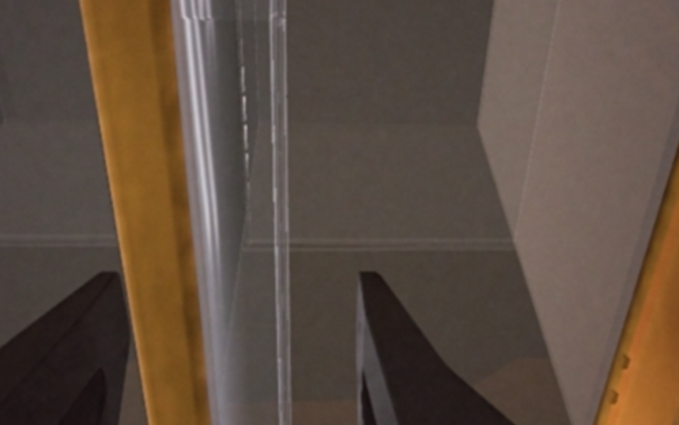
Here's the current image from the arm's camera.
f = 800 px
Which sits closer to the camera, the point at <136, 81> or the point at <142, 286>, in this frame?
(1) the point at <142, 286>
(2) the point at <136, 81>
(2)
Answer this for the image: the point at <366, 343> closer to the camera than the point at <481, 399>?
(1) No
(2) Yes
(1)
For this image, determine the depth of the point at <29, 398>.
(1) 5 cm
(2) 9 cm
(2)
